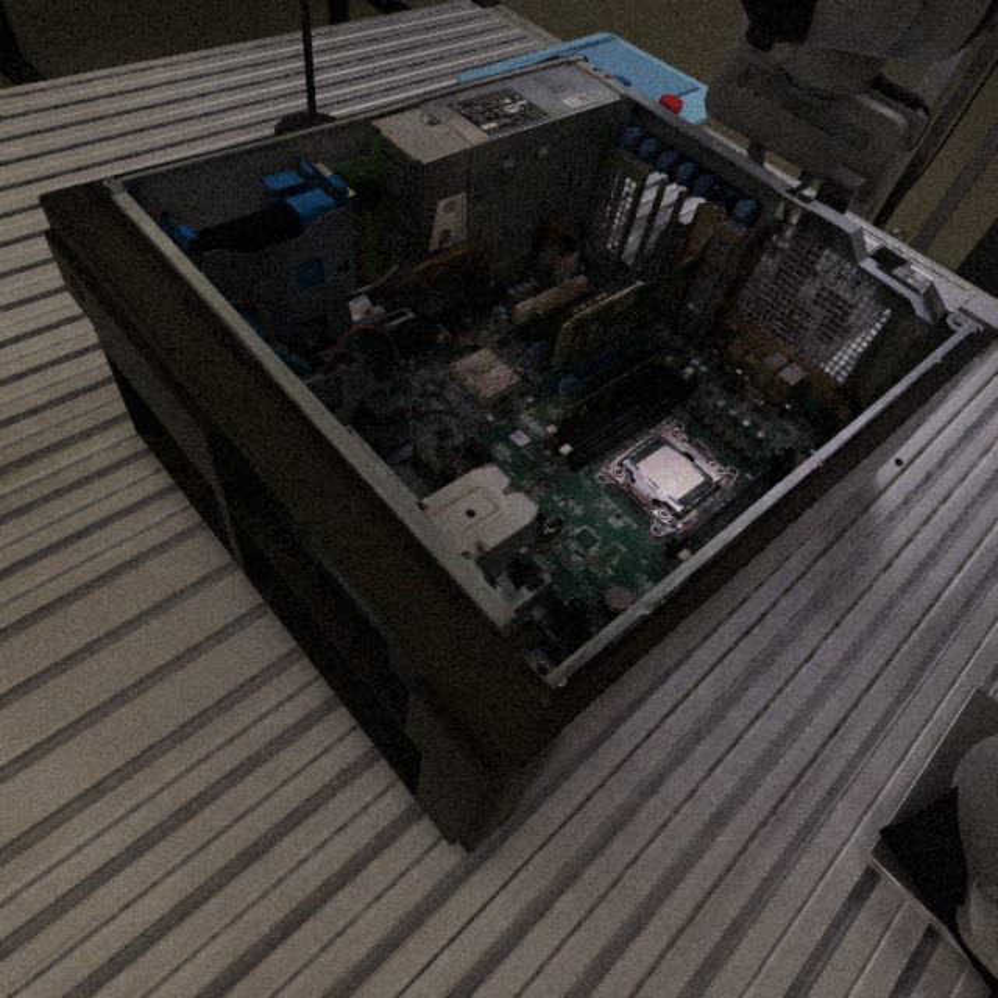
Q: Does the silver processor have a width larger than 3 centimetres? Yes or no?
A: Yes.
Q: Could you estimate how far the silver processor is from the camera, in cm? Round it. Write numbers in words.
A: Fifty-three centimetres.
